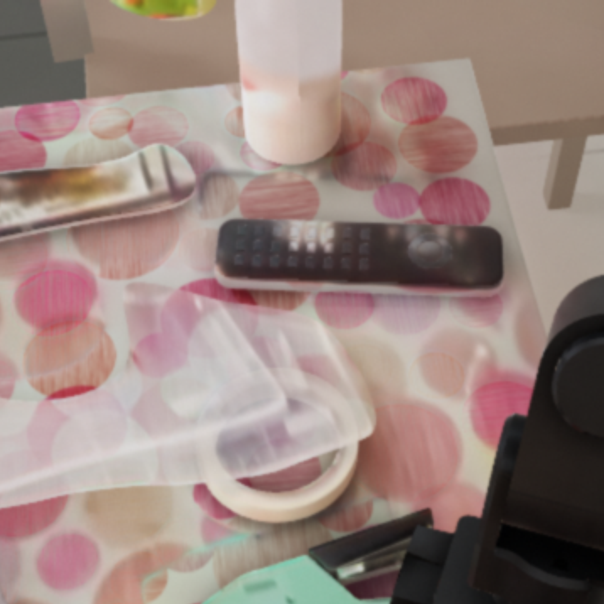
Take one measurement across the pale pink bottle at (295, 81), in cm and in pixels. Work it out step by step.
Real size: about 6.9 cm
Edge pixels: (241, 81), (340, 81)
Size in pixels = 340 - 241 = 99 px
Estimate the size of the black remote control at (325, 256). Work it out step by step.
Real size: about 19.3 cm
Edge pixels: (216, 253), (504, 262)
Size in pixels = sqrt((504 - 216)^2 + (262 - 253)^2) = 288 px
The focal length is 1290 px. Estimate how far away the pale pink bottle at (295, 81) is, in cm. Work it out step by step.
Distance from the camera = focal length * real size / size in pixels = 1290 * 6.9 / 99 = 89.9 cm
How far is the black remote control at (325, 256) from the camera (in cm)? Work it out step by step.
Distance from the camera = focal length * real size / size in pixels = 1290 * 19.3 / 288 = 86.4 cm
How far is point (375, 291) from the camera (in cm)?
86.3
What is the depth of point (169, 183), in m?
0.916
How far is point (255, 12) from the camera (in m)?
0.829
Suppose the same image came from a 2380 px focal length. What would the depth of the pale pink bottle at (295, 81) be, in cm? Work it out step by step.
Distance from the camera = focal length * real size / size in pixels = 2380 * 6.9 / 99 = 165.9 cm
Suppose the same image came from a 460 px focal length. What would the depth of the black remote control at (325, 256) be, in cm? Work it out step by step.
Distance from the camera = focal length * real size / size in pixels = 460 * 19.3 / 288 = 30.8 cm
